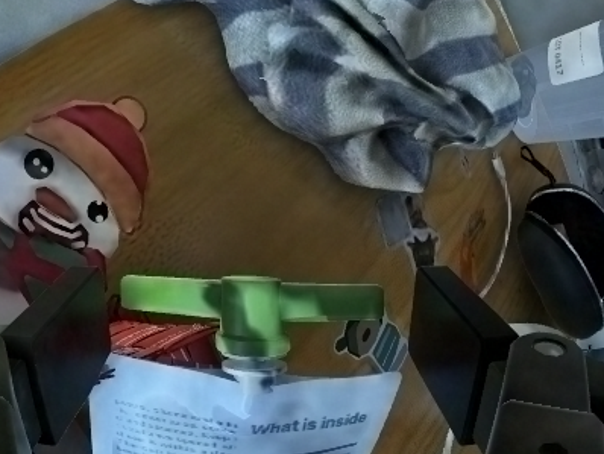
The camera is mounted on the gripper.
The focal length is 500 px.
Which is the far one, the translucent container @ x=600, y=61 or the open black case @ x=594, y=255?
I'd go with the open black case.
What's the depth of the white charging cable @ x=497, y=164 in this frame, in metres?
Maybe 0.390 metres.
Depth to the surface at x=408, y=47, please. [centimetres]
Roughly 24.2 centimetres.
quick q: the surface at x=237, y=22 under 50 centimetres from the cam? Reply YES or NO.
YES.
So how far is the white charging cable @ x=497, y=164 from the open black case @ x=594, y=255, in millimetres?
approx 175 millimetres
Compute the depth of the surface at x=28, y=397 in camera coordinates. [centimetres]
It's about 6.6 centimetres away.
